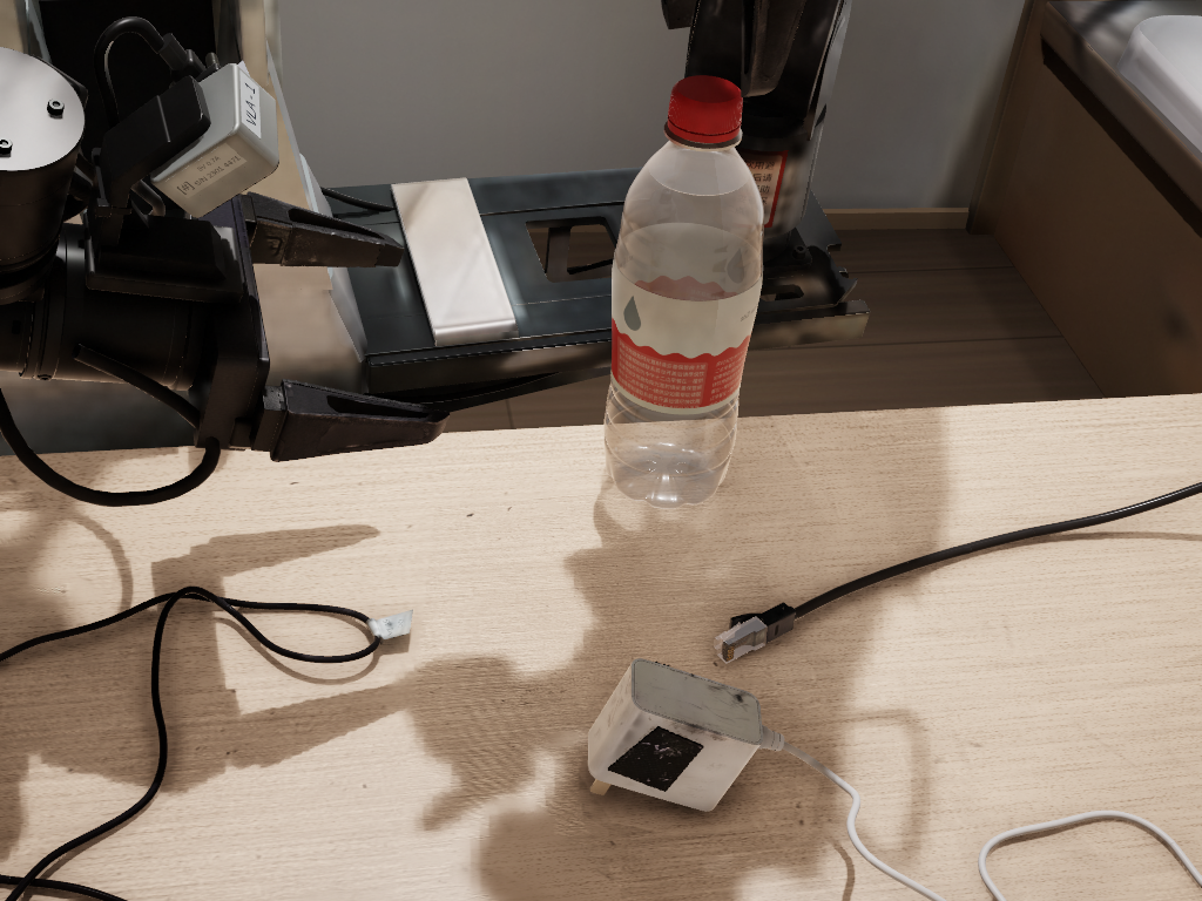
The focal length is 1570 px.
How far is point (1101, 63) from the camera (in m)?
2.107
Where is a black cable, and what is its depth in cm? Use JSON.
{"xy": [1078, 522], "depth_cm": 75.9}
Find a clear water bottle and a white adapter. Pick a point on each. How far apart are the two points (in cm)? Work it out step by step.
Clear water bottle: pixel (691, 350), depth: about 69.4 cm
White adapter: pixel (693, 724), depth: about 58.6 cm
Offset across the image: about 14.7 cm
Depth offset = 69.4 - 58.6 = 10.8 cm
Distance = sqrt(offset across the image^2 + depth offset^2) = sqrt(14.7^2 + 10.8^2) = 18.2 cm
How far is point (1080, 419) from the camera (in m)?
0.841
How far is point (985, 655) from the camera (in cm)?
69.6
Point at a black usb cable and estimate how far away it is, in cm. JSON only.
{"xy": [384, 627], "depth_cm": 67.6}
